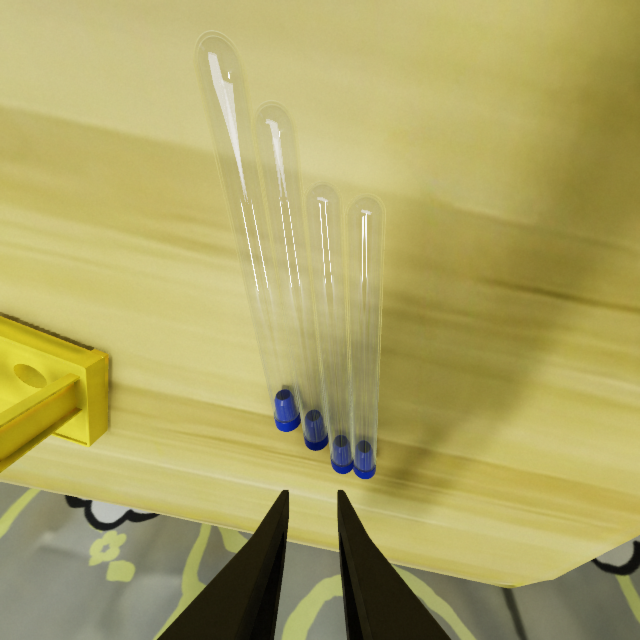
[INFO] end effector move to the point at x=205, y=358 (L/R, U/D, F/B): left: 66 mm / up: 63 mm / forward: 31 mm
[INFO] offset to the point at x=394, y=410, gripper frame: right: 50 mm / up: 29 mm / forward: 32 mm
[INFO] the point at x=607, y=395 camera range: 118 mm
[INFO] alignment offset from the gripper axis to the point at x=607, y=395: right: 160 mm / up: 47 mm
